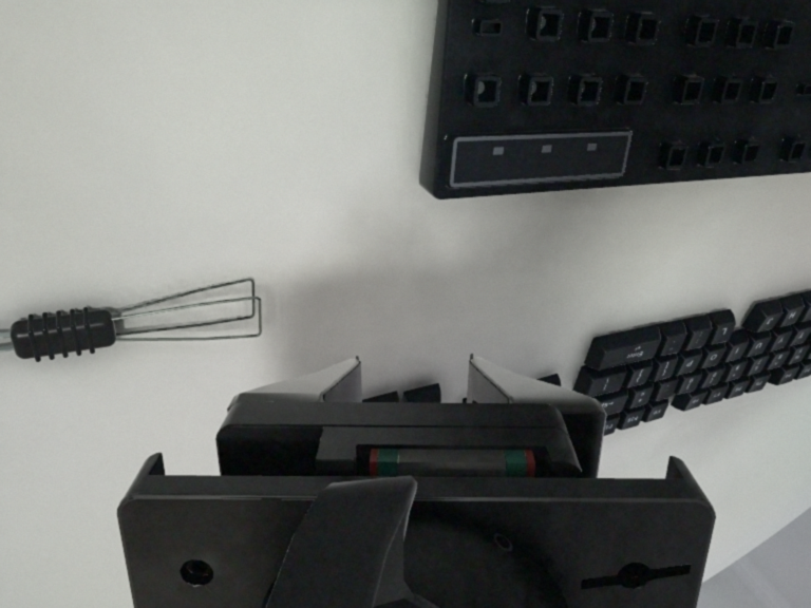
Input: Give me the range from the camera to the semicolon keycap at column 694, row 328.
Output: 367mm
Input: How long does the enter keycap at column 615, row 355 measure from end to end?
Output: 41mm
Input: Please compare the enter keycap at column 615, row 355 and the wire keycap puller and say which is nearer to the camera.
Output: the wire keycap puller
